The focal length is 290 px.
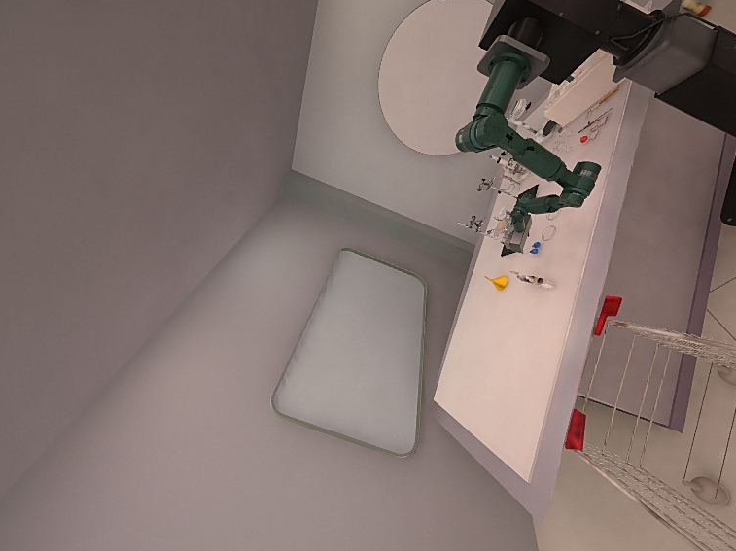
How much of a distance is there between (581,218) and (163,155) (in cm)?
200.8

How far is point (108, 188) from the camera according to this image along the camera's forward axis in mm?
1154

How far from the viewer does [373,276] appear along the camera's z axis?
294.4 centimetres

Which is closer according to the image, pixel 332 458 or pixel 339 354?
pixel 332 458

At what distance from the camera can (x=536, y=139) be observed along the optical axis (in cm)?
201.6

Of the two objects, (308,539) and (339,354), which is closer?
(308,539)

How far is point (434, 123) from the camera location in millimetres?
2819

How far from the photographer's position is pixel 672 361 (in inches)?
53.48

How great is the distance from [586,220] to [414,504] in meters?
1.797

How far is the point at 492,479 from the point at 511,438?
970mm

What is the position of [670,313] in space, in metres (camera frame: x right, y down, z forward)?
(1.452, 0.183, 1.386)

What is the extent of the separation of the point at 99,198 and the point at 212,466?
54.29 inches

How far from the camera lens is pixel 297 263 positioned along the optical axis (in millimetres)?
2710

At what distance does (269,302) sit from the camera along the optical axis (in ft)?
7.583

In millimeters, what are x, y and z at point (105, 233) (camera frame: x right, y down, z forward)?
(-1122, -178, 1221)

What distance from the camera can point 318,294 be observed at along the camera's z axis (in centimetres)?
253.6

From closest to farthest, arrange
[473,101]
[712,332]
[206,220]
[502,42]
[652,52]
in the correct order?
[502,42] < [652,52] < [712,332] < [206,220] < [473,101]
